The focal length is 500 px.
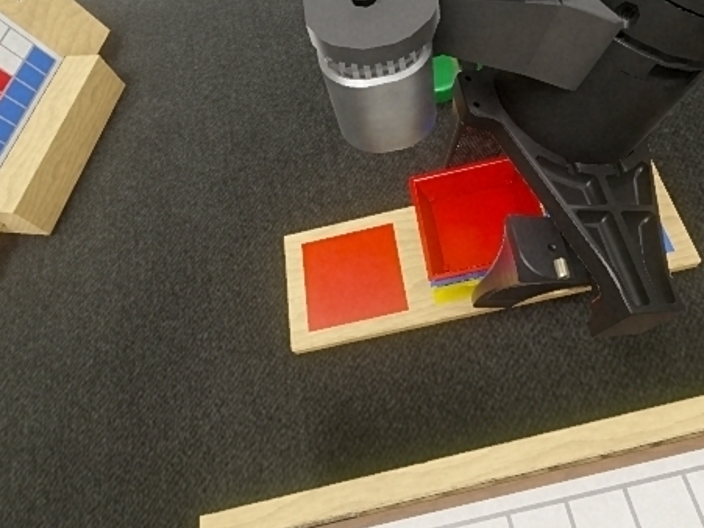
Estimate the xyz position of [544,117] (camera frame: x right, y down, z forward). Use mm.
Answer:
(61, -46, 148)

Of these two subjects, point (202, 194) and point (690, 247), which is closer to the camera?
point (690, 247)

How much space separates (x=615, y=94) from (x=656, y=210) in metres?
0.044

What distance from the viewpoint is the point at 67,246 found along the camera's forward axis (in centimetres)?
34.5

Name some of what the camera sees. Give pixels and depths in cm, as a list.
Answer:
- easel (71,122): 35.9 cm

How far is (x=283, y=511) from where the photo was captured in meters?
0.145

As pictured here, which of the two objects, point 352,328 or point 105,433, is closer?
point 352,328

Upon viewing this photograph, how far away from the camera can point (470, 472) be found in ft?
0.443

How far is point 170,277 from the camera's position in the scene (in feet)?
1.026

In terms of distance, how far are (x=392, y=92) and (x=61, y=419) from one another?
0.275 metres

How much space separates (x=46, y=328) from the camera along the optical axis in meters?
0.320

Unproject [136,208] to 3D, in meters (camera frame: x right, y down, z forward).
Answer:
(-0.138, -0.037, 0.344)

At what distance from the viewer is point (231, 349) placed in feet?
0.921

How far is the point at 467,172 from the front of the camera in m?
0.245

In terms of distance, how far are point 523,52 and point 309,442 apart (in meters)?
0.199

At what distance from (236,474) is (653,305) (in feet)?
0.673

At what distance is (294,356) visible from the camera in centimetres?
26.9

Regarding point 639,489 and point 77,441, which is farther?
point 77,441
